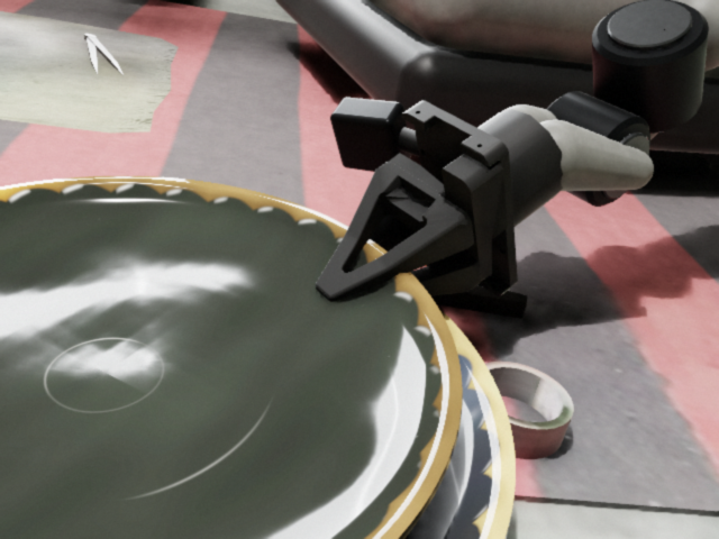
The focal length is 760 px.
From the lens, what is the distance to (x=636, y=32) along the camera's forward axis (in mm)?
438

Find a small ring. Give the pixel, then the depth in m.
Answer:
(557, 411), 0.377 m

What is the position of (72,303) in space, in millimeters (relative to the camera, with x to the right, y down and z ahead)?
(-137, 16, 362)

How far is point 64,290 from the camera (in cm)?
37.0

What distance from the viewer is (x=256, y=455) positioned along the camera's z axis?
0.29m

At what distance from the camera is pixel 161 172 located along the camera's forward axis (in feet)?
1.87

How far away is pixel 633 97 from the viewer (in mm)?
447

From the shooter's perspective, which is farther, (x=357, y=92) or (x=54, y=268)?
(x=357, y=92)

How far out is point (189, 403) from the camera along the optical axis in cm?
31.4

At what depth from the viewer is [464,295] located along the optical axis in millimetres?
467

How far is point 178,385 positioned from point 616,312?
30.7 cm

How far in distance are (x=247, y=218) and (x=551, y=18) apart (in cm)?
31.5

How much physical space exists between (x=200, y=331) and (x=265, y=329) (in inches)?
1.19

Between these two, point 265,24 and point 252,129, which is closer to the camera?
point 252,129

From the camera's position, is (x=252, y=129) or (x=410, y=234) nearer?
(x=410, y=234)

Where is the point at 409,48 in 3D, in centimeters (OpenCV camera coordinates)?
(3.9, -17.4, 60.0)

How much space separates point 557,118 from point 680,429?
0.621 feet

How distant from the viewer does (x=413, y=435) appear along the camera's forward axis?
29.6cm
